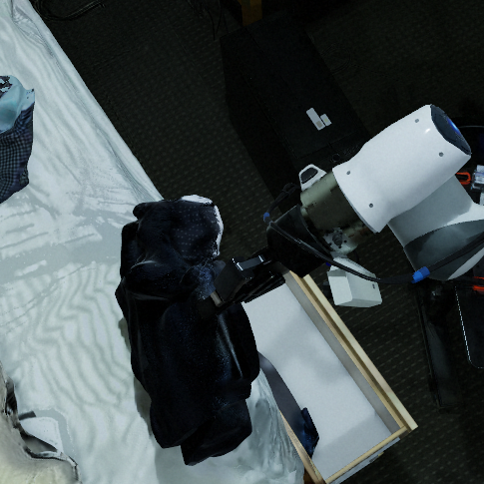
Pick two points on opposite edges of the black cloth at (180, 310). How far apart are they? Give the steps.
True size ≈ 35.8 cm
Endpoints: (150, 201), (221, 455)
Size in the image = √((221 - 150)² + (455 - 201)²) = 264 px
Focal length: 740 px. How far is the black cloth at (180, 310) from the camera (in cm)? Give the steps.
Distance from the camera = focal length · true size / size in the image = 740 · 35.8 / 264 = 100.3 cm
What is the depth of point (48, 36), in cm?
146.0
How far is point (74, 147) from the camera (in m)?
1.31
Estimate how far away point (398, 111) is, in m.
2.61
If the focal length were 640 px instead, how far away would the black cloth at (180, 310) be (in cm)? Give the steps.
Distance from the camera = focal length · true size / size in the image = 640 · 35.8 / 264 = 86.8 cm
